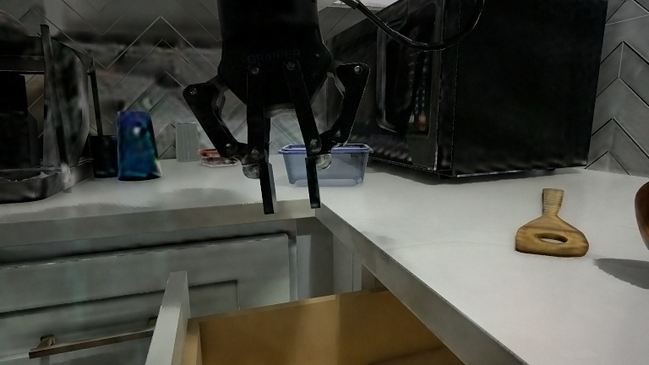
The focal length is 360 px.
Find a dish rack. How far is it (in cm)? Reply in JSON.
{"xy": [72, 91], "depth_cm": 61.1}
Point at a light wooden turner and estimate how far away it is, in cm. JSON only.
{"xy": [572, 246], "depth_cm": 32.0}
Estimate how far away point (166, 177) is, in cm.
74.8
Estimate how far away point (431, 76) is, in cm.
59.3
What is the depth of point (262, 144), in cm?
25.3
